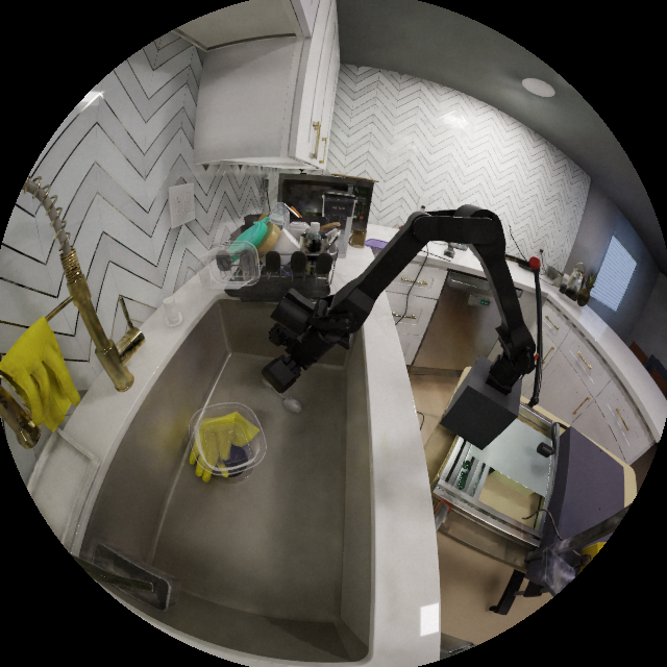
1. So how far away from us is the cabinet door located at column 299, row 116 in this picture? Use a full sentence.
The range from the camera to the cabinet door located at column 299, row 116 is 0.435 m.
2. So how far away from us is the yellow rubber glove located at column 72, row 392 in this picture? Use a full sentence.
The range from the camera to the yellow rubber glove located at column 72, row 392 is 0.176 m.
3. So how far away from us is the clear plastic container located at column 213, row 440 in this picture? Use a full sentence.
The range from the camera to the clear plastic container located at column 213, row 440 is 0.482 m.
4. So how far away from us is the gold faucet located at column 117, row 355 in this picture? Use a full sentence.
The range from the camera to the gold faucet located at column 117, row 355 is 0.287 m.
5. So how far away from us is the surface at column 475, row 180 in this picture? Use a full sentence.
The range from the camera to the surface at column 475, row 180 is 1.347 m.
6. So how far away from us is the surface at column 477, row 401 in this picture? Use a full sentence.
The range from the camera to the surface at column 477, row 401 is 0.432 m.
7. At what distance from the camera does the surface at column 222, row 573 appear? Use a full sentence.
The surface at column 222, row 573 lies at roughly 0.253 m from the camera.
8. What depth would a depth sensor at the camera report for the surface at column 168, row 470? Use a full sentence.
The camera sees the surface at column 168, row 470 at a depth of 0.375 m.
